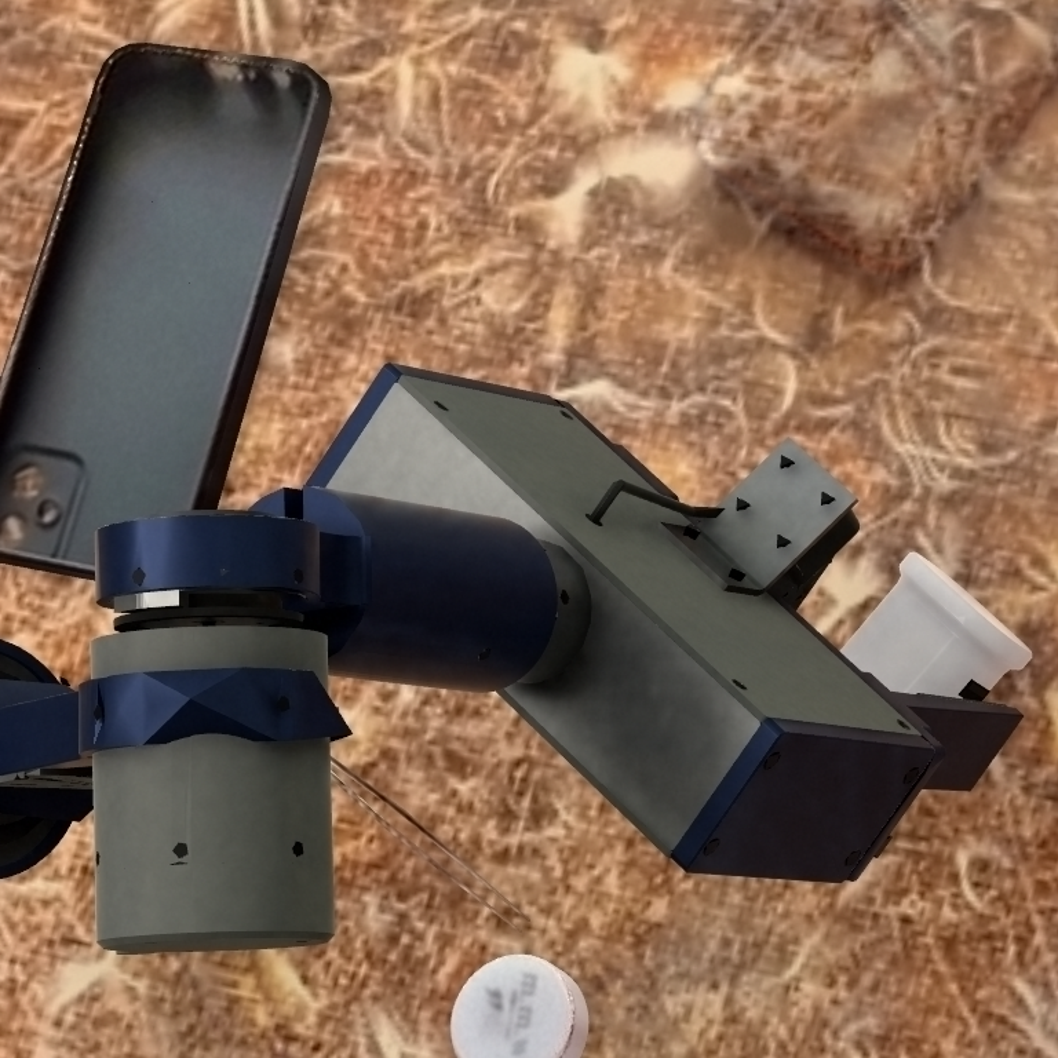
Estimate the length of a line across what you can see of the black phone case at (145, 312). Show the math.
Actual size ≈ 17.1 cm
Opposite edges: (70, 575), (220, 51)
Apparent size = √((220 − 70)² + (575 − 51)²) = 545 px
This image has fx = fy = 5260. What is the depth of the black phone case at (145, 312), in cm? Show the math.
Depth = focal length × actual size ÷ apparent size = 5260 × 17.1 ÷ 545 = 165.0 cm
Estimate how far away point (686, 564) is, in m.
1.342
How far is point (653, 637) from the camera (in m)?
1.289
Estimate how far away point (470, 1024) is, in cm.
150.2
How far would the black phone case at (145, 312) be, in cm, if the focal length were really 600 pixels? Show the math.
Depth = focal length × actual size ÷ apparent size = 600 × 17.1 ÷ 545 = 18.8 cm
